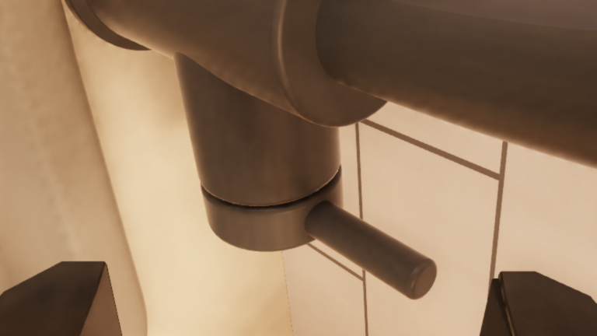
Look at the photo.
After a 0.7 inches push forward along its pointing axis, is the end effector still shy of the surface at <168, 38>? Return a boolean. True
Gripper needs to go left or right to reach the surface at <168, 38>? Left
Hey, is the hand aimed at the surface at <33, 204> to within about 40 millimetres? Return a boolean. False
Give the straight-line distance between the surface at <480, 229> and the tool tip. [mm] 52 millimetres
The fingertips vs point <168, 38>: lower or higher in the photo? Lower
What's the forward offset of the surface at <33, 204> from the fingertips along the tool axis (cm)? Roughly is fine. 5 centimetres
